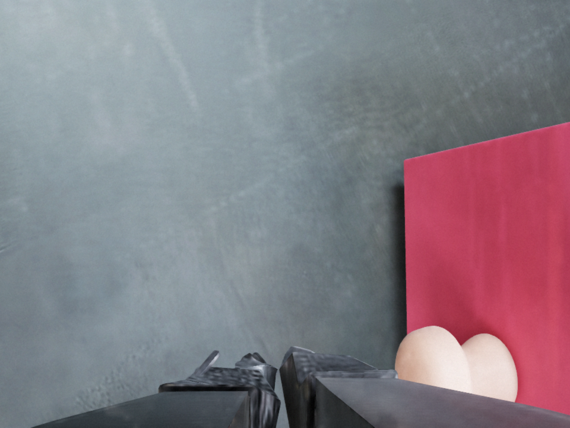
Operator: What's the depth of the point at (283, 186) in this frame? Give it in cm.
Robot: Close to 19.1 cm.
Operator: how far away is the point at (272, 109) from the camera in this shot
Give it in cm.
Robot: Estimated at 19.0 cm.
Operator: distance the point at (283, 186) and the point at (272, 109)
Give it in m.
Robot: 0.025 m
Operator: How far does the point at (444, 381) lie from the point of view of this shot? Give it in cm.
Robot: The camera is 13.0 cm from the point at (444, 381).
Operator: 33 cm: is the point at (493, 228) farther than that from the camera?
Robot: no
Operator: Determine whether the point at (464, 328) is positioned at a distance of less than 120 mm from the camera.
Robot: no
